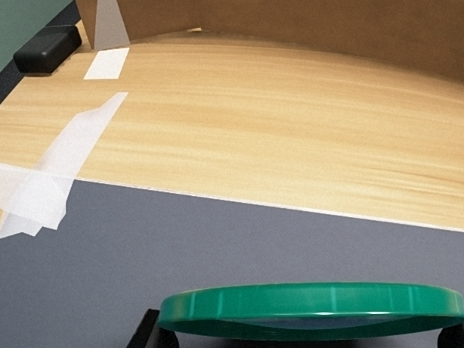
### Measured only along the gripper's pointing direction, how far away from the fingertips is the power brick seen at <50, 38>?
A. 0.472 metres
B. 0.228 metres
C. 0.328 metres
B.

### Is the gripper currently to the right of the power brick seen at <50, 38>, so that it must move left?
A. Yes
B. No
A.

